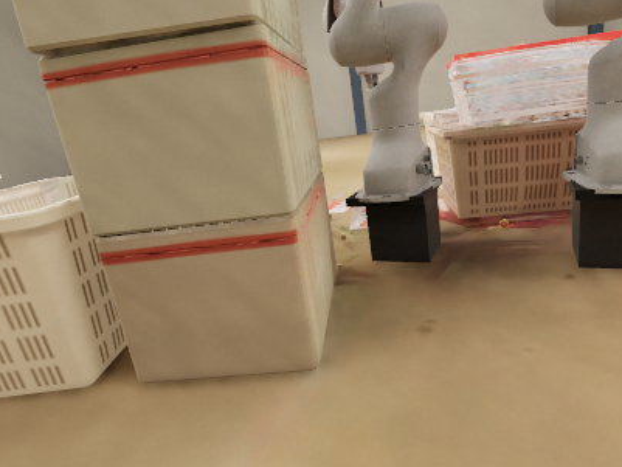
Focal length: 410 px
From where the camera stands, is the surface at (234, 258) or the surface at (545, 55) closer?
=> the surface at (234, 258)
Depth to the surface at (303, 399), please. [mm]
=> roughly 556 millimetres
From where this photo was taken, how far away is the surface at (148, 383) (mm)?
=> roughly 655 millimetres
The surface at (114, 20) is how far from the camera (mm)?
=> roughly 485 millimetres
